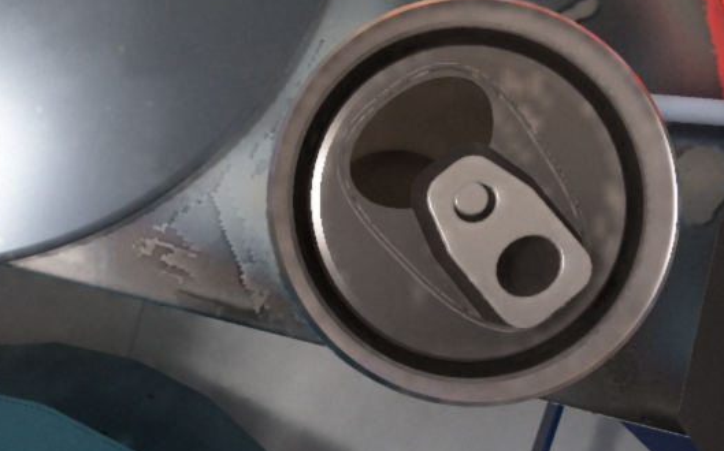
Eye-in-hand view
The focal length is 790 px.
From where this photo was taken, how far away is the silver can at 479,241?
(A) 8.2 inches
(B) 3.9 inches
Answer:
B
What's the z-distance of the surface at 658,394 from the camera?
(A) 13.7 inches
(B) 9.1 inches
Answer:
B
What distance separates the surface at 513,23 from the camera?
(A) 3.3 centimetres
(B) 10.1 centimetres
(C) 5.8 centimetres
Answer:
B
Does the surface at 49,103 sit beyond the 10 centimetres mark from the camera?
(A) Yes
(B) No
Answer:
A
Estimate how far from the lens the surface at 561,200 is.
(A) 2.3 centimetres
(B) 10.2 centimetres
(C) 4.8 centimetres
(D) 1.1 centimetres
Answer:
B
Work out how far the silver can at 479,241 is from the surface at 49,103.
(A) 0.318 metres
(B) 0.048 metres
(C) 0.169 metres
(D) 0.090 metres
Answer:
C
